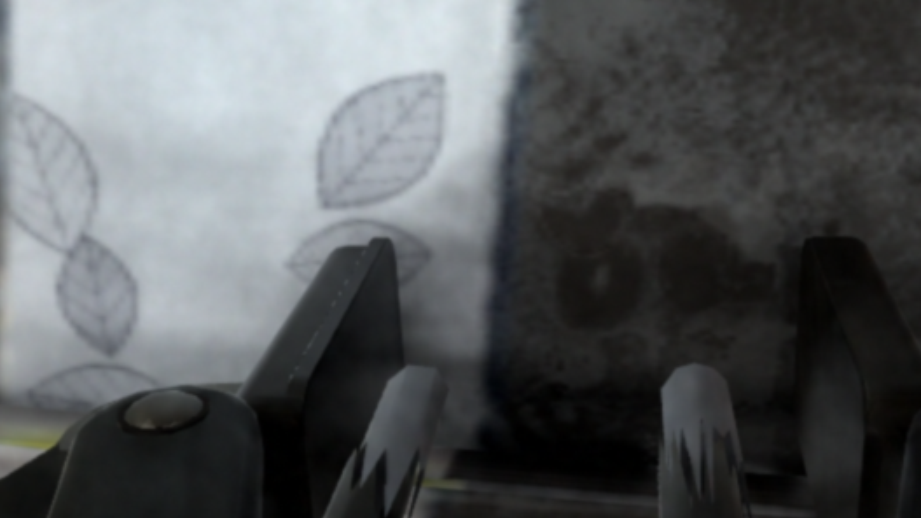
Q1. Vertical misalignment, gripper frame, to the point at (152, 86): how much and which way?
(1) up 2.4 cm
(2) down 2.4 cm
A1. 1

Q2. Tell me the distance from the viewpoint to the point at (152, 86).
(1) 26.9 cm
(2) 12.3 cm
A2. 2

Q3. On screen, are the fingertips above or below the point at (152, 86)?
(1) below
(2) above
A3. 1

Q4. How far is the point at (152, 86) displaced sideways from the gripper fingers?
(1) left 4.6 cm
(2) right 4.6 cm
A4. 1

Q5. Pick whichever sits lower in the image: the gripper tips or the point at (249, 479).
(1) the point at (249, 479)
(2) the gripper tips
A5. 1

